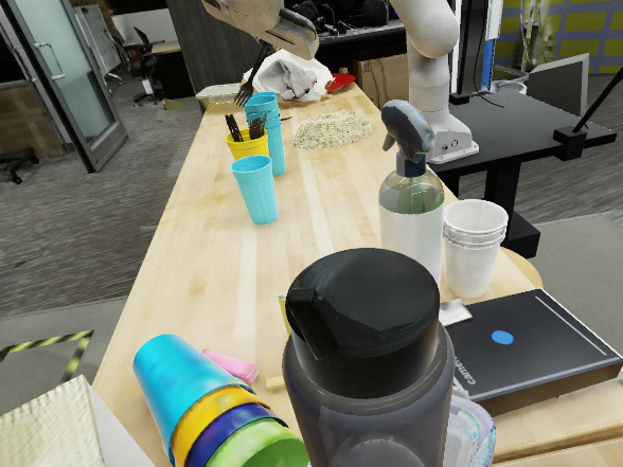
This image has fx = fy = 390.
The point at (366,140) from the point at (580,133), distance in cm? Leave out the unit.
62.5
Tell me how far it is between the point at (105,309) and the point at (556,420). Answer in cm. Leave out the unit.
230.6
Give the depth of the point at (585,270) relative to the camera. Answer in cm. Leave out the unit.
185.8
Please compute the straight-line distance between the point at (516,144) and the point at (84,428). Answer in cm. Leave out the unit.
125.5
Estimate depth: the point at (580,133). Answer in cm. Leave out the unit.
107.4
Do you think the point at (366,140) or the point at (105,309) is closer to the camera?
point at (366,140)
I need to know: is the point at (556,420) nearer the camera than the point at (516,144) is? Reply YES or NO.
YES.
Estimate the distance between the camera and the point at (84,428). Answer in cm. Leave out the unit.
20.0
